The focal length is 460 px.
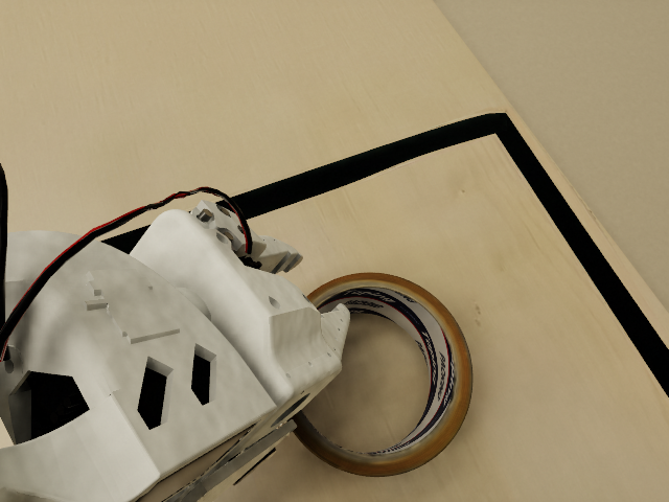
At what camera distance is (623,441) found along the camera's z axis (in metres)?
0.246

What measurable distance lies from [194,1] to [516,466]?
38.6cm

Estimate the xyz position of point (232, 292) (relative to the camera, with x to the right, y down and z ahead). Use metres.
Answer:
(-0.027, 0.011, 0.120)

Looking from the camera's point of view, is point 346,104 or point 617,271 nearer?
point 617,271

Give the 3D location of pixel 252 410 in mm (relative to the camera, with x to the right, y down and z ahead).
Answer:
(-18, 35, 102)

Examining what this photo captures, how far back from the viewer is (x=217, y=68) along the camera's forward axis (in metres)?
0.332

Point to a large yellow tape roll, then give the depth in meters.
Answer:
(442,400), 0.218 meters

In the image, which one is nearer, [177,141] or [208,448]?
[208,448]

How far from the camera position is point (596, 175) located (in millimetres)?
324

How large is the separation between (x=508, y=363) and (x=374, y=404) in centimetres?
8.0

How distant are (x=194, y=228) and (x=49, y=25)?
1.051 feet

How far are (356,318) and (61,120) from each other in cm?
24.0

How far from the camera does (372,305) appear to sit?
0.827 ft

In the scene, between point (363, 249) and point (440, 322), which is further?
point (363, 249)

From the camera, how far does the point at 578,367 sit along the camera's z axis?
10.25 inches

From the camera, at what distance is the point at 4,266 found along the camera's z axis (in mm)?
82

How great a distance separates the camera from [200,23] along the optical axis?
348 mm

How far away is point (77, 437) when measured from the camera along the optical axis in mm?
77
